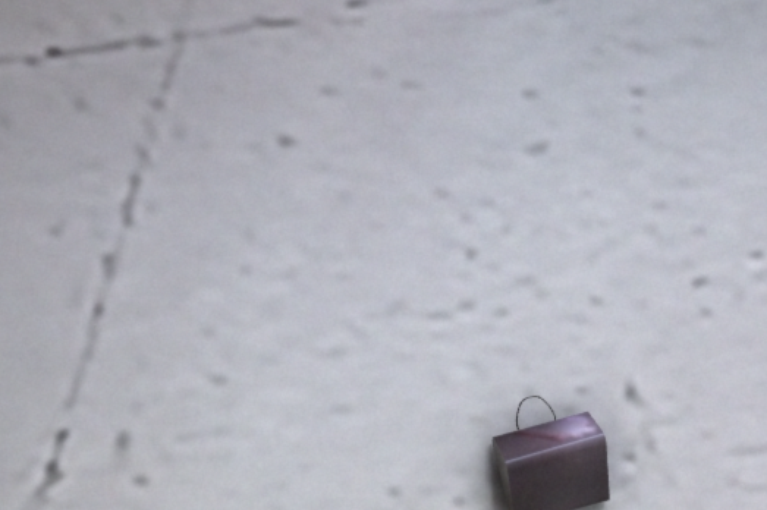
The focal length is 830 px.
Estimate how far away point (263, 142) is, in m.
0.157
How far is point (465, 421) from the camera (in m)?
0.161
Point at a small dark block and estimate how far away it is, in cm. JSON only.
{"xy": [560, 475], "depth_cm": 15.4}
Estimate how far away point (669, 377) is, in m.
0.165
